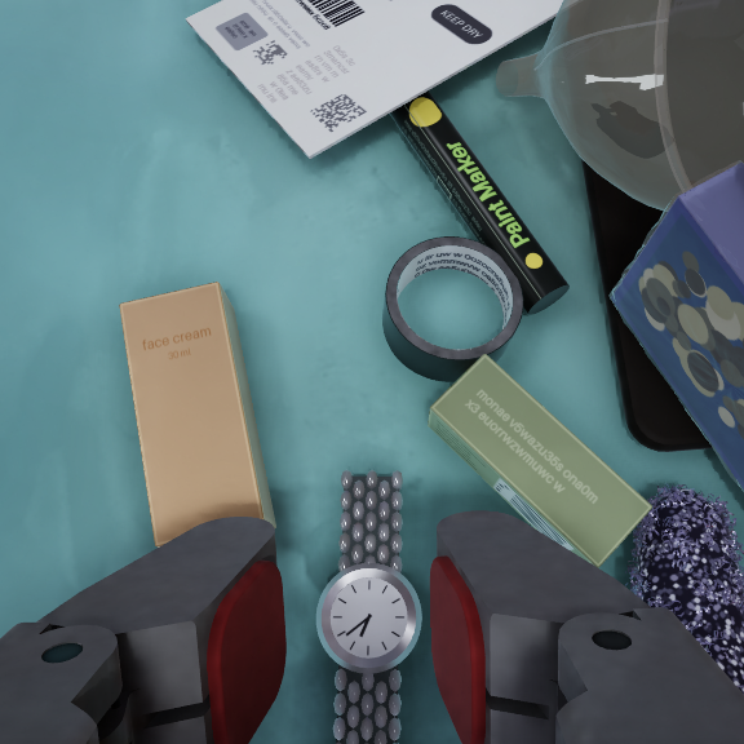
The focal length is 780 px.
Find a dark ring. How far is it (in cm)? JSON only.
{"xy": [510, 291], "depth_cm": 22.1}
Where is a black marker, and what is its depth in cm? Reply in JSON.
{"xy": [434, 141], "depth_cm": 23.3}
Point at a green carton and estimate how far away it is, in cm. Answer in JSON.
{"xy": [486, 416], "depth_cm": 20.1}
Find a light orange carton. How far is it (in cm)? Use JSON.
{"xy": [186, 364], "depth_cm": 20.7}
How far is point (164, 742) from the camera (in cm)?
13.5
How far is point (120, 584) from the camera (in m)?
0.14
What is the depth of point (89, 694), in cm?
11.4
